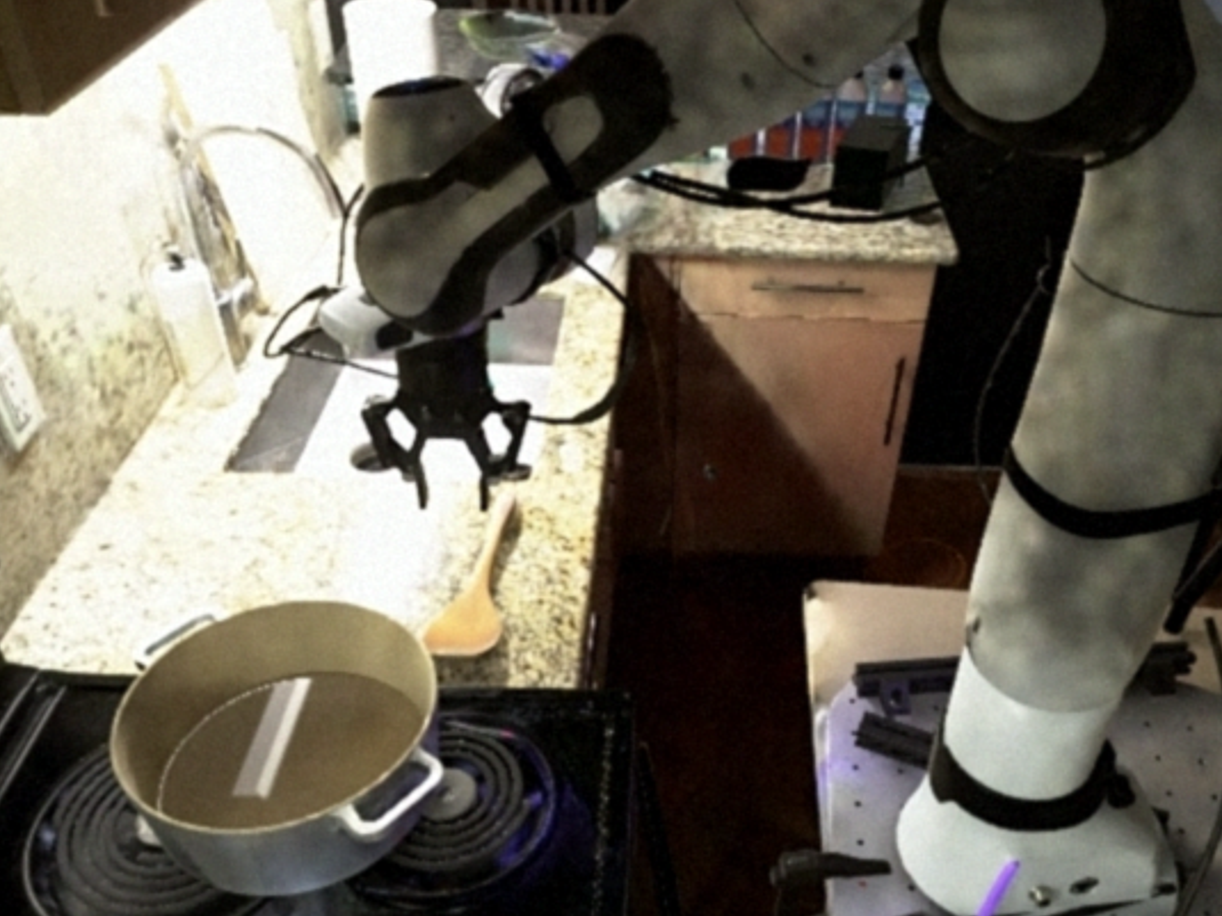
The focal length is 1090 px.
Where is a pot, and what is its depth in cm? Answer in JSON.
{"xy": [254, 764], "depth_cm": 92.2}
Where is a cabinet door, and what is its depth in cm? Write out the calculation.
Position in the image: (802, 464)
Endpoints: (676, 430), (901, 438)
Span in the image = sqrt((901 - 676)^2 + (438 - 430)^2) = 225 px
Actual span: about 45.7 cm
Depth = focal length * actual span / span in the image = 1090 * 45.7 / 225 = 221.4 cm
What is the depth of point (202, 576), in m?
1.232
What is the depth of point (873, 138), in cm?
201.8
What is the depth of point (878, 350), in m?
2.087
